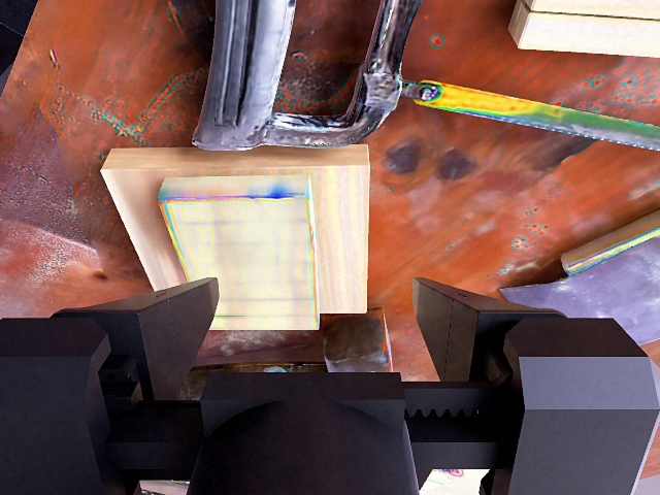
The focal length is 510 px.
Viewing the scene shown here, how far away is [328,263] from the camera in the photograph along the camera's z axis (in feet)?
1.002

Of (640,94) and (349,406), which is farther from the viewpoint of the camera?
(640,94)

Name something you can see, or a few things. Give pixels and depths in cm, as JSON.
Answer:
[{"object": "pale wood block", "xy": [585, 254], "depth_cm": 31.6}, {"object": "grey metal hacksaw", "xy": [237, 66], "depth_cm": 21.2}]

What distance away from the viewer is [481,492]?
163 millimetres

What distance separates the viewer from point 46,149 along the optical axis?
27.0 cm

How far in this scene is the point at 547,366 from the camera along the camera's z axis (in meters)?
0.130

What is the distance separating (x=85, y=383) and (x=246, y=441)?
47mm

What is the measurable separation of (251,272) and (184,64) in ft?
0.371

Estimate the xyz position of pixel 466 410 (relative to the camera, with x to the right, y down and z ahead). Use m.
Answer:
(0.038, 0.046, 0.143)

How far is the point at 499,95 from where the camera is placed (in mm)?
231

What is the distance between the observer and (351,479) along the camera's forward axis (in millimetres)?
102

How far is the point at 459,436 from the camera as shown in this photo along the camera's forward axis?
141mm

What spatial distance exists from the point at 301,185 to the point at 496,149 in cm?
10.5

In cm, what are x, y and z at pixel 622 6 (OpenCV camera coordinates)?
(11.4, -9.4, 19.9)

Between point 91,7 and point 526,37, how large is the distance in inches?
7.16

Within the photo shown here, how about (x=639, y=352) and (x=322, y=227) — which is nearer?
(x=639, y=352)

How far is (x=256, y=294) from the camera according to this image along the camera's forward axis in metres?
0.301

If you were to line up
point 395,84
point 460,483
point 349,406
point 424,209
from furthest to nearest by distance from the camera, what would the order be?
point 460,483 → point 424,209 → point 395,84 → point 349,406
